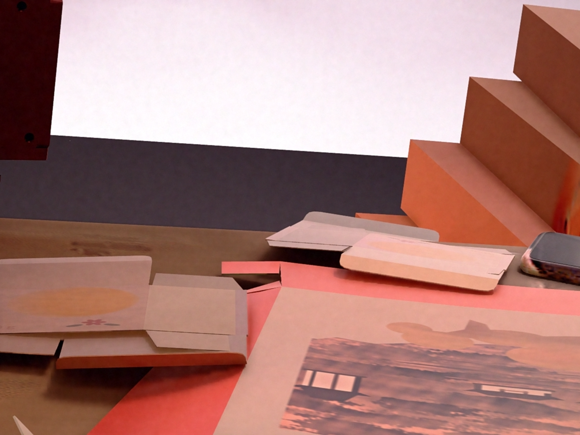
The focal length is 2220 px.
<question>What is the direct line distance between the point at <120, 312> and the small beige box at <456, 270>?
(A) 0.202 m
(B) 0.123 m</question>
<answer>A</answer>
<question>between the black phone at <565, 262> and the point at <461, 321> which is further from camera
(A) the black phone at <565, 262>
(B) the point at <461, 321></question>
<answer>A</answer>
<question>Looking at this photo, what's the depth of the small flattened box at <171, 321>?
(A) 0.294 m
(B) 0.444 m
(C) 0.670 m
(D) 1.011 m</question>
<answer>D</answer>
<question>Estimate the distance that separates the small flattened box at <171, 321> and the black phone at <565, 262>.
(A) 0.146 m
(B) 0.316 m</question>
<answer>B</answer>
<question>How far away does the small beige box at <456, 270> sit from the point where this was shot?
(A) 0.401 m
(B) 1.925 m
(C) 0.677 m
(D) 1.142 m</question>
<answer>D</answer>
